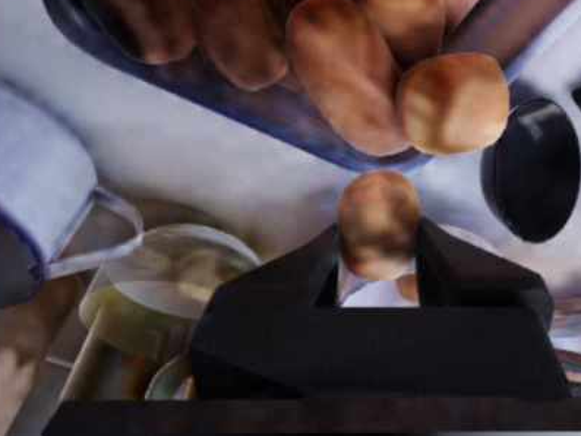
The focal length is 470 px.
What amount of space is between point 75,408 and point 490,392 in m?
0.067

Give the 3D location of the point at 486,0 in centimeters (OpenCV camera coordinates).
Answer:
(8.7, -9.7, 18.6)

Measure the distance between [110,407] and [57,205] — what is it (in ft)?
0.707

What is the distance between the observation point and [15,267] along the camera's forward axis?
0.334 m

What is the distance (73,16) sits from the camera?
0.634 ft

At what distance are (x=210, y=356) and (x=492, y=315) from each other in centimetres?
5.5

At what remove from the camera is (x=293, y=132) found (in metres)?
0.225

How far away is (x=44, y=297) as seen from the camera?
0.383 m

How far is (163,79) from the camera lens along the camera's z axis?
0.691 feet

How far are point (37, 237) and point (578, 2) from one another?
27.2cm

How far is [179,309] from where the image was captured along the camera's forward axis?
404mm

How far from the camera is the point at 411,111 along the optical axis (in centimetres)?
17.7

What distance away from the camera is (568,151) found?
23.5 cm

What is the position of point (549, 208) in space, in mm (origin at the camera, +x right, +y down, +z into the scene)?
(145, -5, 240)

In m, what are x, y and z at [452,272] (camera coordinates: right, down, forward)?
(0.036, 0.012, 0.101)

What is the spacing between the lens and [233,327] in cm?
9.9

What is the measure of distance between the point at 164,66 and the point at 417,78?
0.361ft

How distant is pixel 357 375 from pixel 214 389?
0.030 meters
